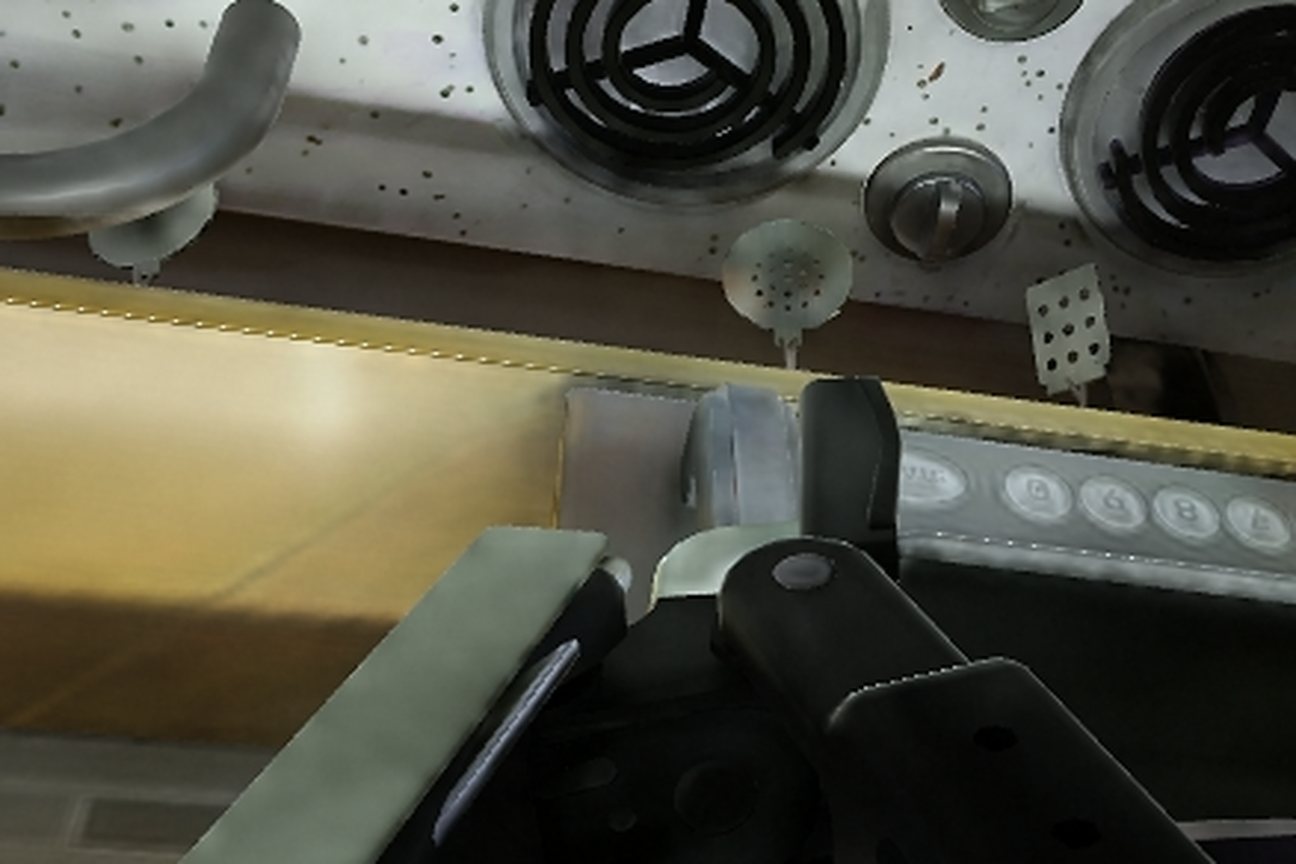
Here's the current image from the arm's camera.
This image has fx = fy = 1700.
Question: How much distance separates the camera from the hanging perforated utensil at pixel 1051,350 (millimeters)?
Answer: The camera sees the hanging perforated utensil at pixel 1051,350 at a depth of 564 millimeters.

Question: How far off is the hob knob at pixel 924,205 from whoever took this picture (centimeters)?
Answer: The hob knob at pixel 924,205 has a depth from the camera of 61 centimeters.

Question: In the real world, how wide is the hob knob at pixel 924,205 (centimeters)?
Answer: In reality, the hob knob at pixel 924,205 is 4 centimeters wide.

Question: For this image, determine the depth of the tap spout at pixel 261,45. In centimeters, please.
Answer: The range from the camera to the tap spout at pixel 261,45 is 41 centimeters.

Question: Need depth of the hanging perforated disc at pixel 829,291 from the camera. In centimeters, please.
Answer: Looking through the camera, the hanging perforated disc at pixel 829,291 is about 55 centimeters away.

